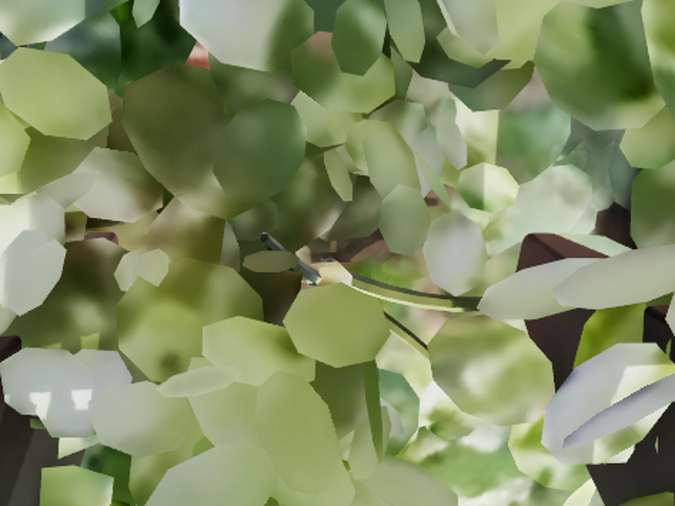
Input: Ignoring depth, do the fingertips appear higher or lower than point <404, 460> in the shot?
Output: higher
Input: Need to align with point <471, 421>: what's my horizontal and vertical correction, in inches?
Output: 1.5 right / 2.0 down
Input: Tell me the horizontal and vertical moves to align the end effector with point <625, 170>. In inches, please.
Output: 2.5 right / 0.1 up
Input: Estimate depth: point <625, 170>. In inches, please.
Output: 5.5
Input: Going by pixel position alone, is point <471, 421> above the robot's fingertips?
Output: no
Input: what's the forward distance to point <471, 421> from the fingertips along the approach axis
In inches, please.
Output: 0.7
